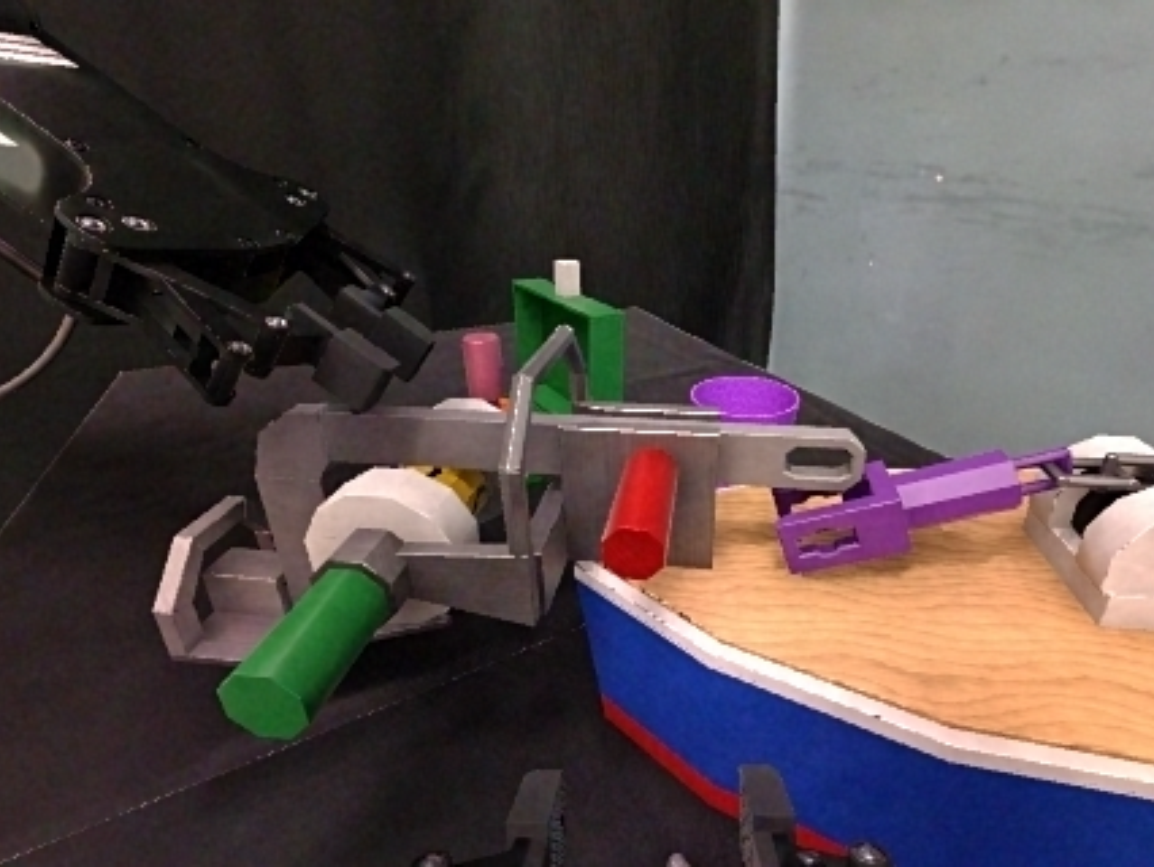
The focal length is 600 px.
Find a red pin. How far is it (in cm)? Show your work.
Pixel: (635, 526)
Edge pixels: (609, 509), (671, 519)
Apparent span = sqrt((671 - 609)**2 + (519 - 509)**2) = 63 px
Actual span ~ 1.6 cm
Distance from the camera = focal length * actual span / apparent span = 600 * 1.6 / 63 = 15.2 cm
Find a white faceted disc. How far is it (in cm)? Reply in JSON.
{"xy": [426, 508], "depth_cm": 17.6}
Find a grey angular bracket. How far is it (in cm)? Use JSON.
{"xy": [250, 616], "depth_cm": 24.0}
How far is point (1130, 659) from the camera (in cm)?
17.0
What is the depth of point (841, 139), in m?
0.829
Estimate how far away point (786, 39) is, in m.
0.879
